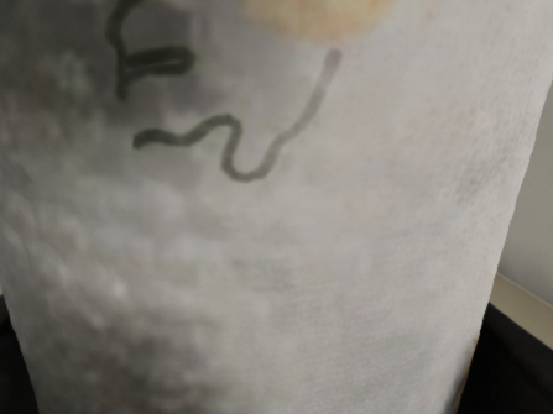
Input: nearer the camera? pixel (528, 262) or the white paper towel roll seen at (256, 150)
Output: the white paper towel roll seen at (256, 150)
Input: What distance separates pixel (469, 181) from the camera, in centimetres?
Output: roughly 5.1 centimetres
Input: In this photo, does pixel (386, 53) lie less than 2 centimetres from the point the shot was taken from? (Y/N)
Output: N
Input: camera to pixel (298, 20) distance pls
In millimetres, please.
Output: roughly 37 millimetres
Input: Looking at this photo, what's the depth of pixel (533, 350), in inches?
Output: roughly 3.5 inches
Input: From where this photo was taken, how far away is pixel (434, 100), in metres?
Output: roughly 0.043 metres
